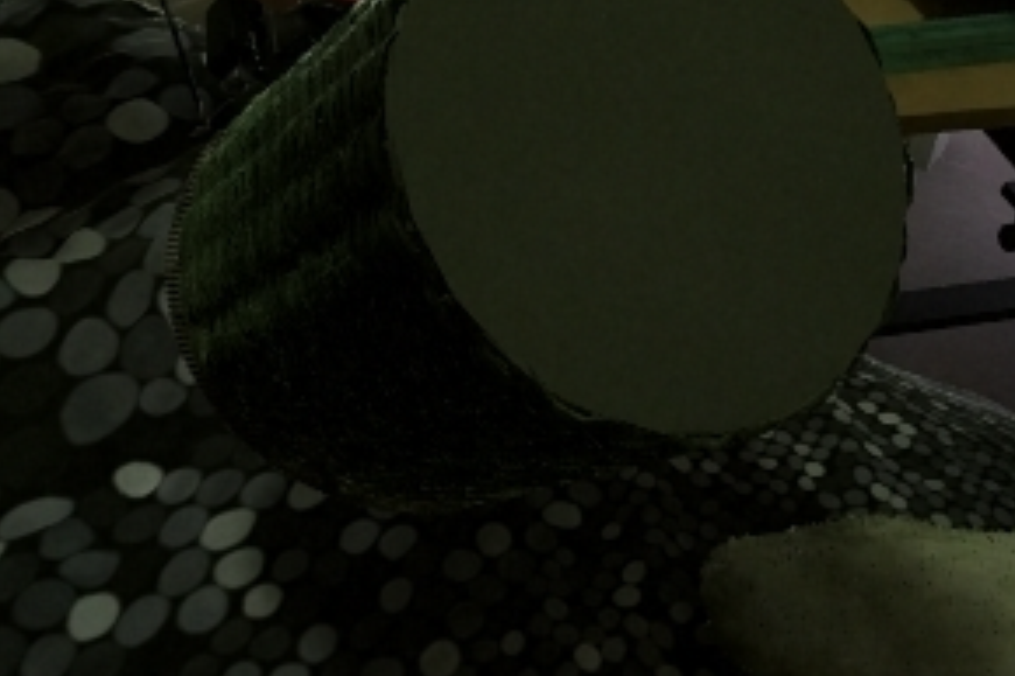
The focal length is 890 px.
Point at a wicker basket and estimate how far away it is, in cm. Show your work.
Location: (596, 103)
Opposite edges: (350, 11), (758, 437)
Size in pixels = sqrt((758 - 350)**2 + (437 - 11)**2) = 590 px
Physical size ~ 18.0 cm
Distance from the camera = focal length * physical size / size in pixels = 890 * 18.0 / 590 = 27.2 cm
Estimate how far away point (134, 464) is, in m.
0.56
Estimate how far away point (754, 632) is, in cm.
42.7
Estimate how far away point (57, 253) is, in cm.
69.4
